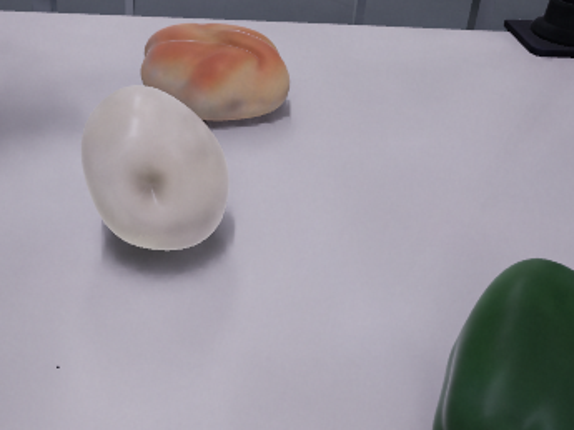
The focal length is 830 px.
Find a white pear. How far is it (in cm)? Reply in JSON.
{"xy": [135, 150], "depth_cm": 35.1}
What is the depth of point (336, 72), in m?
0.599
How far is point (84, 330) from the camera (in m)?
0.349
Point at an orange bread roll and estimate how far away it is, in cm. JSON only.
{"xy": [242, 79], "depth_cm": 50.3}
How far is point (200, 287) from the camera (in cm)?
37.8
